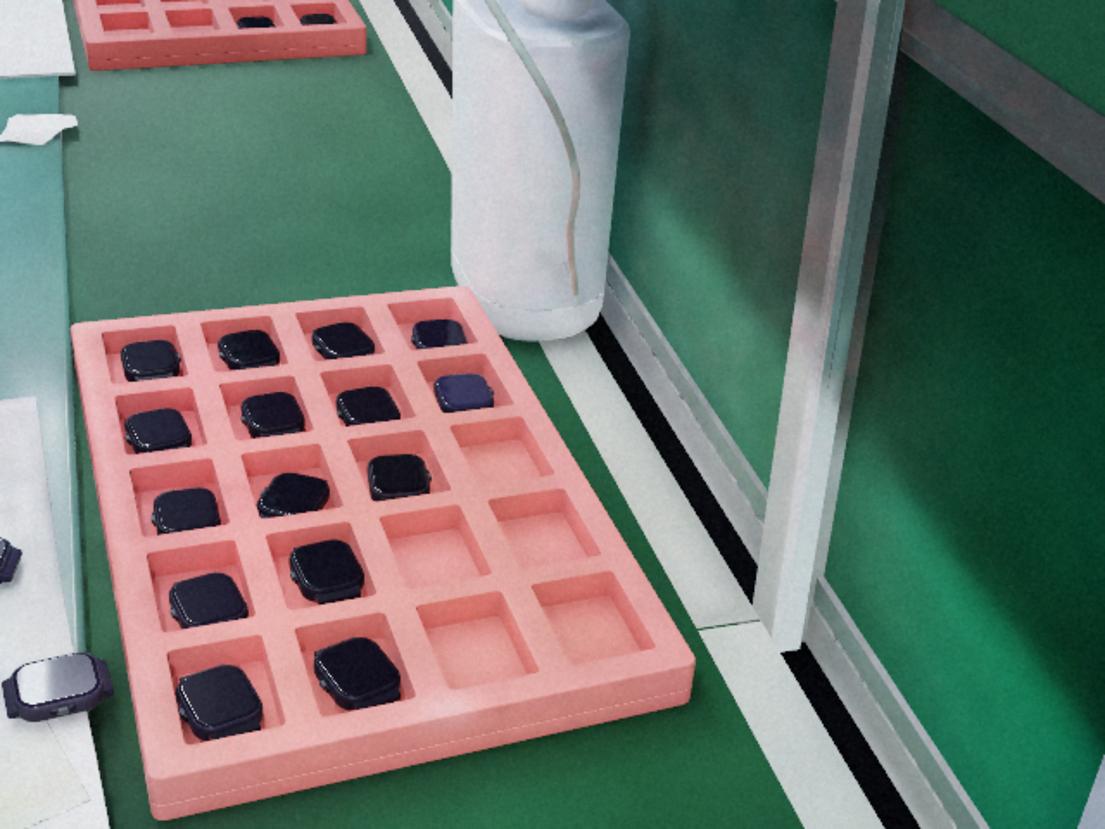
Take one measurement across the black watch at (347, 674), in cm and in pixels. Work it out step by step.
Actual size ≈ 4.7 cm
Opposite edges: (319, 680), (395, 665)
Apparent size = √((395 − 319)² + (680 − 665)²) = 77 px
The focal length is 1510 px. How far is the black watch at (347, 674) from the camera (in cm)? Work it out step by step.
Distance = focal length × actual size ÷ apparent size = 1510 × 4.7 ÷ 77 = 92.2 cm
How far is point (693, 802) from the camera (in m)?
0.896
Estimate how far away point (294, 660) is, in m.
0.925
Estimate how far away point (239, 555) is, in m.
1.007
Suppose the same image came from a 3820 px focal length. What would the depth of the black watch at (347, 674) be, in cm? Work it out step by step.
Distance = focal length × actual size ÷ apparent size = 3820 × 4.7 ÷ 77 = 233.2 cm
